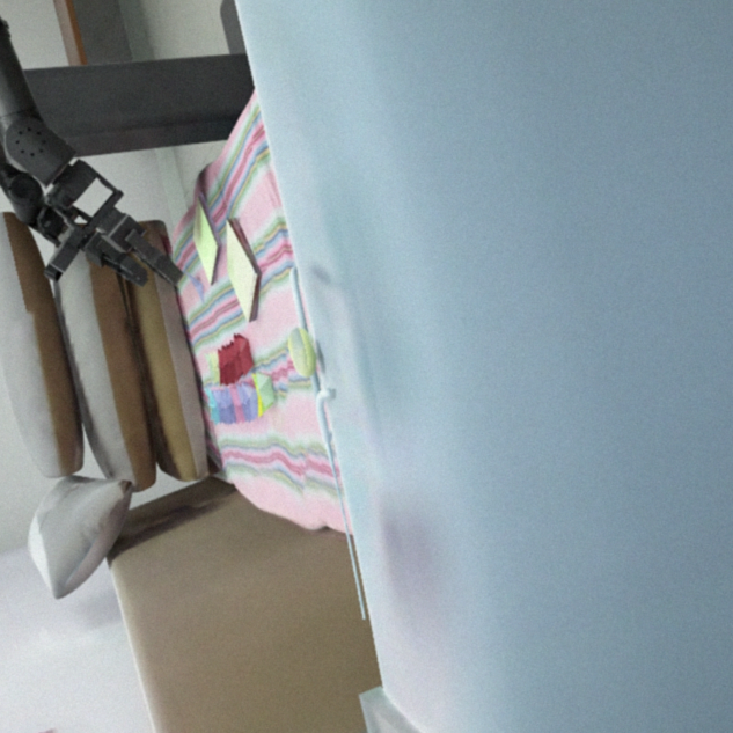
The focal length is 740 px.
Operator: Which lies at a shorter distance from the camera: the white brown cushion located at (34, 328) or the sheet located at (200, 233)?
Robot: The sheet
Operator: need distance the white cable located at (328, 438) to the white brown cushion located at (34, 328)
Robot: About 155 cm
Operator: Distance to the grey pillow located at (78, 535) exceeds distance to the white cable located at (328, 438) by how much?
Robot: About 119 cm
